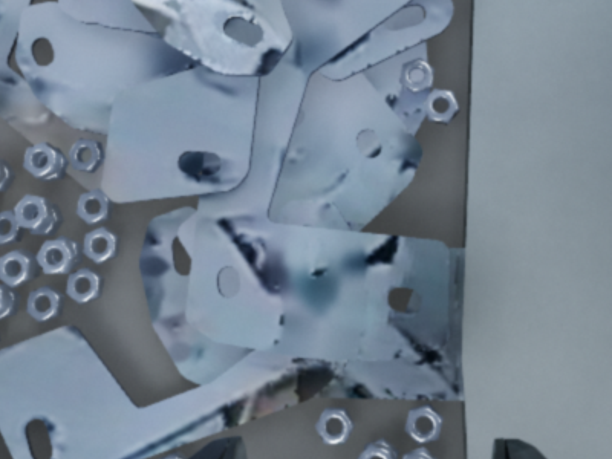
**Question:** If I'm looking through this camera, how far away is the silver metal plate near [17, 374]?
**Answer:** approximately 7.1 inches

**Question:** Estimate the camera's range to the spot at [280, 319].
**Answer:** approximately 6.6 inches

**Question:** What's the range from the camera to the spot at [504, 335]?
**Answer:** approximately 6.5 inches

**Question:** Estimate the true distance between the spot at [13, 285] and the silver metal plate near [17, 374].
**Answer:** approximately 0.7 inches

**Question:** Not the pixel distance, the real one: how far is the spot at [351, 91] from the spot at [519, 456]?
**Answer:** approximately 4.3 inches

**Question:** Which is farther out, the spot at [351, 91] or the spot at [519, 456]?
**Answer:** the spot at [351, 91]

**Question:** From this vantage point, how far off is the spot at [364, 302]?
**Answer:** approximately 6.4 inches

